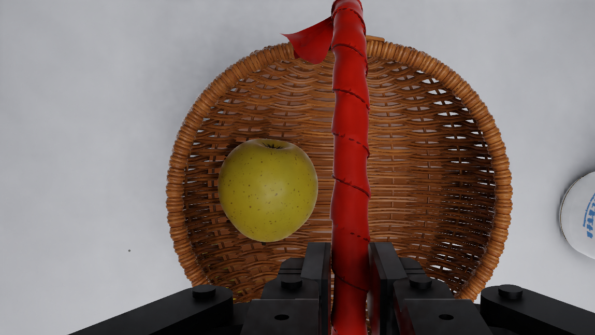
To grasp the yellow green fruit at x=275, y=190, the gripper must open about 0.057 metres.
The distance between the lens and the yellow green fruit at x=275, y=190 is 0.307 metres.
